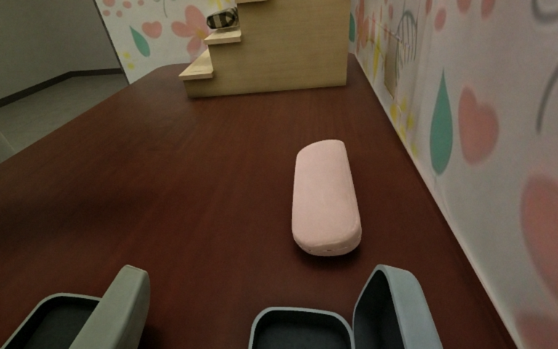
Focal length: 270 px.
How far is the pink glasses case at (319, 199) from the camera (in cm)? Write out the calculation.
True size ≈ 5.6 cm
Opposite edges: (292, 203), (355, 194)
Apparent size = √((355 − 292)² + (203 − 194)²) = 64 px
Depth = focal length × true size / apparent size = 270 × 5.6 / 64 = 23.6 cm
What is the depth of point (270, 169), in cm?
34.1
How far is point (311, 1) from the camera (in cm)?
47.9
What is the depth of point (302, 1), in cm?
47.9
